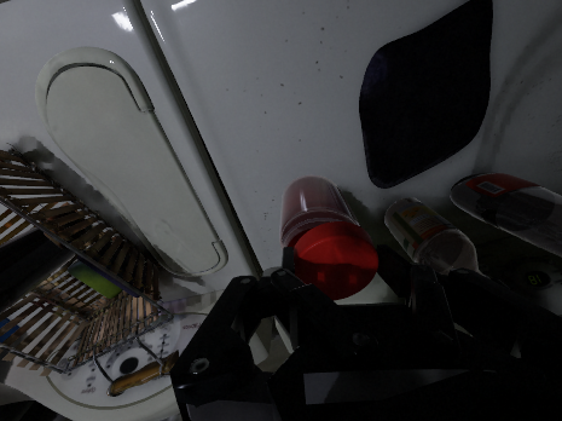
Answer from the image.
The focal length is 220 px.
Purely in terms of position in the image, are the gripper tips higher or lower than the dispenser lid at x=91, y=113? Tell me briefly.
In the image, the gripper tips appear lower than the dispenser lid at x=91, y=113.
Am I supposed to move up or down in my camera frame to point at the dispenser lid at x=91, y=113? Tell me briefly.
Move up in the image.
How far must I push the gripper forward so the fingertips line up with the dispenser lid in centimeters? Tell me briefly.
That'd be 15.0 cm.
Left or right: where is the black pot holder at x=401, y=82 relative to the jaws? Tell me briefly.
Right, no doubt.
